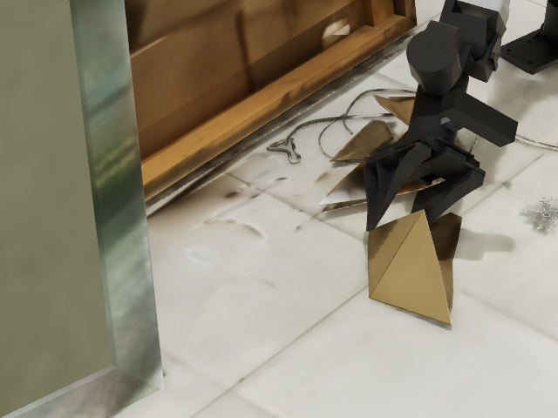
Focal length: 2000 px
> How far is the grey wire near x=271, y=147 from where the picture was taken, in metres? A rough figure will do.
2.5 m
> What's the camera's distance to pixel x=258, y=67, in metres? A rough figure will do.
2.6 m
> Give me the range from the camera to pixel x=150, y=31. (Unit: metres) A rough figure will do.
2.4 m
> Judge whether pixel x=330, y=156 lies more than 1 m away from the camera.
yes
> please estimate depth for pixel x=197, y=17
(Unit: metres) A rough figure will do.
2.4 m
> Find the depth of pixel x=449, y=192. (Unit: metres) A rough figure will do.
2.3 m
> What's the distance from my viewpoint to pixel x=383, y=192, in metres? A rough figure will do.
2.3 m
